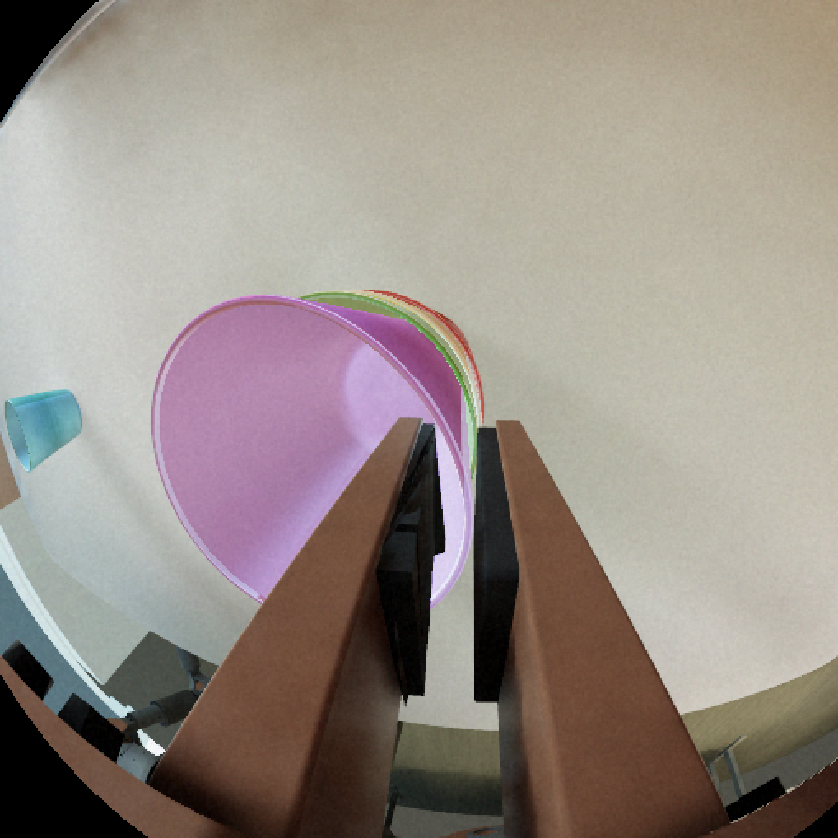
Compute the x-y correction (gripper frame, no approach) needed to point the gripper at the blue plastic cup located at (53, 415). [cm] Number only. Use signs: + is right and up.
(-40.9, -4.0)
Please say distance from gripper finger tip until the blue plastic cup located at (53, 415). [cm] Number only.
43.1
